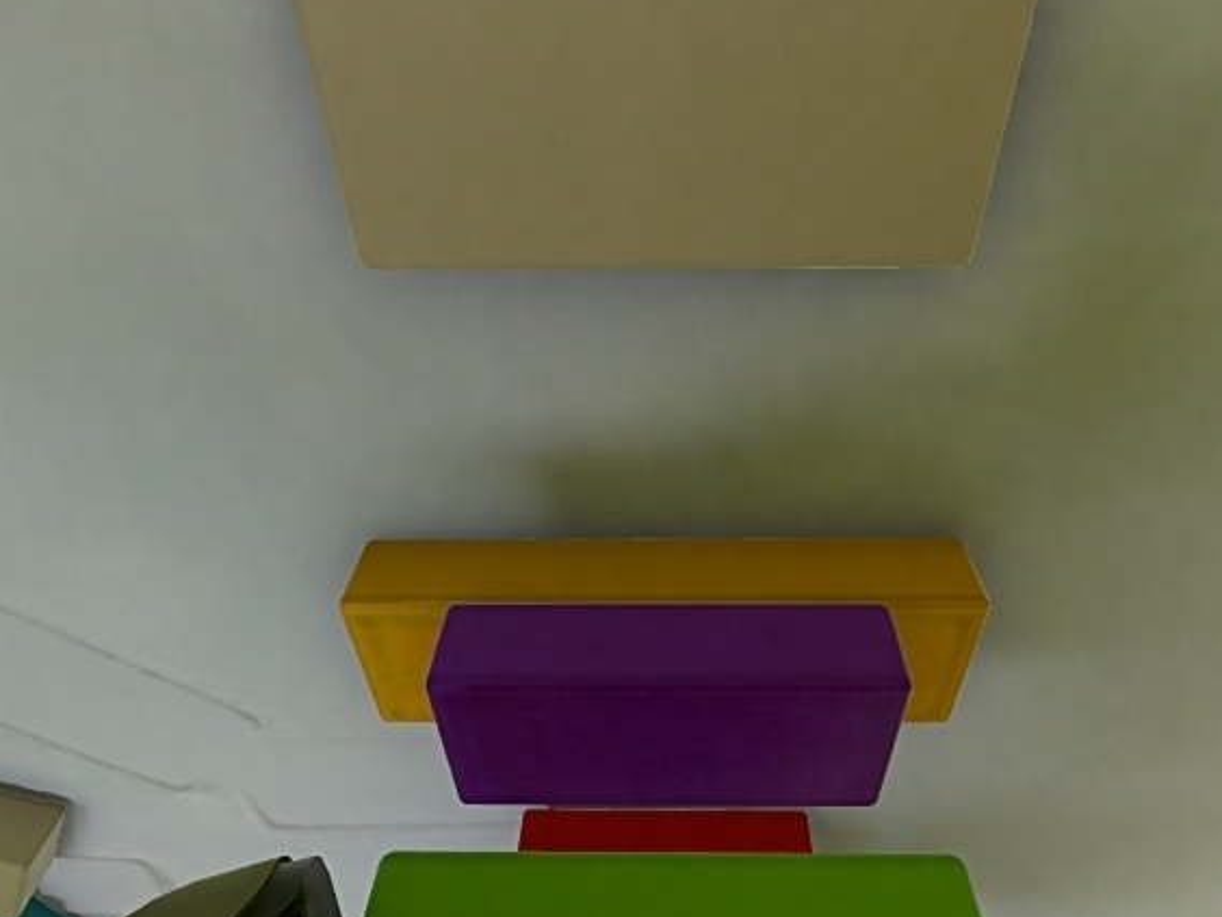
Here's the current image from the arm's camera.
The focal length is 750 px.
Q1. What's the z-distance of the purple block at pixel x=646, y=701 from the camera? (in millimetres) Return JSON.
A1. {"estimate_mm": 92}

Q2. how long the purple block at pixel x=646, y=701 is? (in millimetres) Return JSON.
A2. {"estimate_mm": 59}

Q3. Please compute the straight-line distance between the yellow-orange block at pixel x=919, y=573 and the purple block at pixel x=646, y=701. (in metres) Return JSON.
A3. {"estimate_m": 0.042}

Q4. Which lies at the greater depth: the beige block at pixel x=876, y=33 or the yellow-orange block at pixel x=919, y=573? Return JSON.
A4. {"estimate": "yellow-orange block"}

